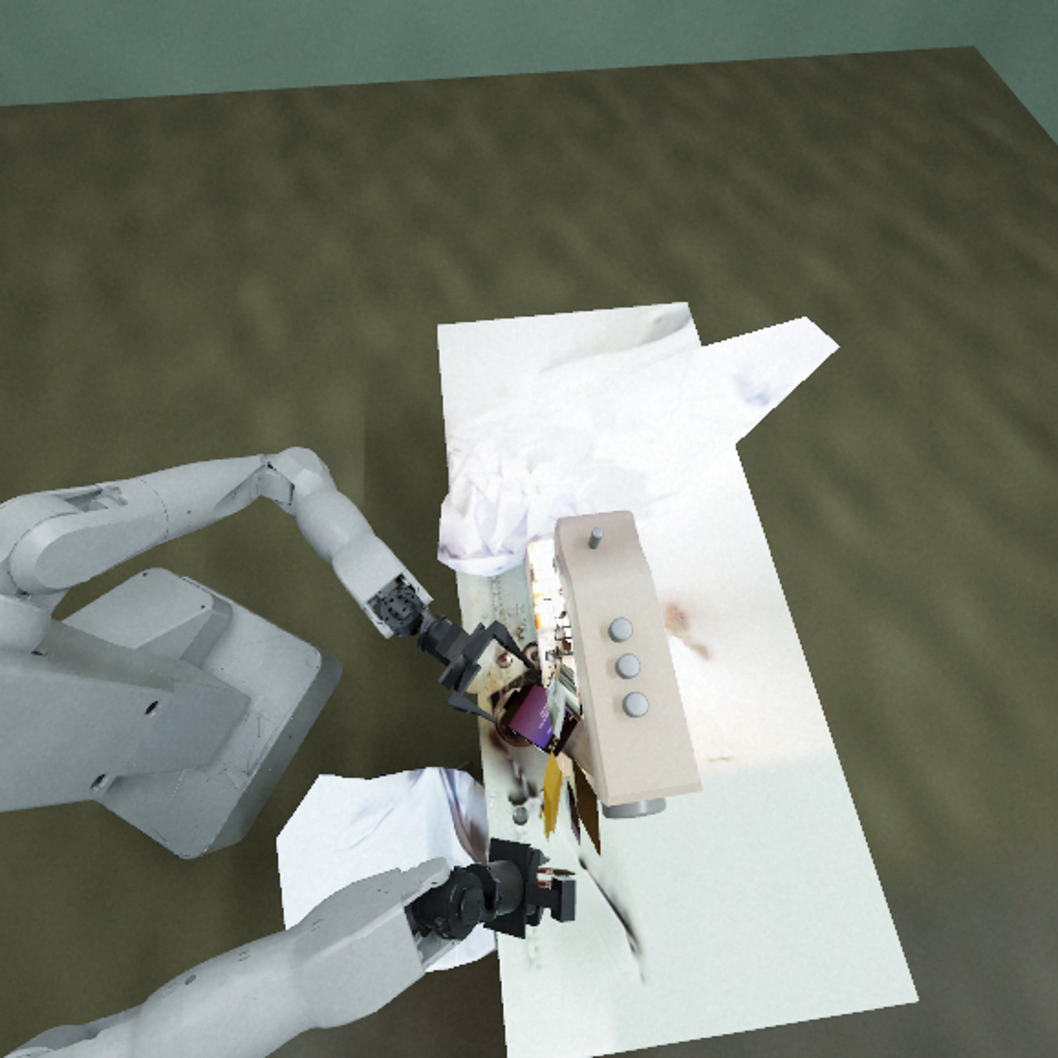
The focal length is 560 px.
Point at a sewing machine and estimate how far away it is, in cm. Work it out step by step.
Position in the image: (628, 680)
Edge pixels: (587, 514), (624, 818)
Apparent size = √((624 − 587)² + (818 − 514)²) = 306 px
Actual size ≈ 37.7 cm
Distance from the camera = focal length × actual size ÷ apparent size = 560 × 37.7 ÷ 306 = 69.0 cm
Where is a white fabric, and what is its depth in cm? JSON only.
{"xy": [489, 515], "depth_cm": 104.2}
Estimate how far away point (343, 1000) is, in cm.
59.0
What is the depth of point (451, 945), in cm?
64.9
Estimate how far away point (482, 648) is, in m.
0.824
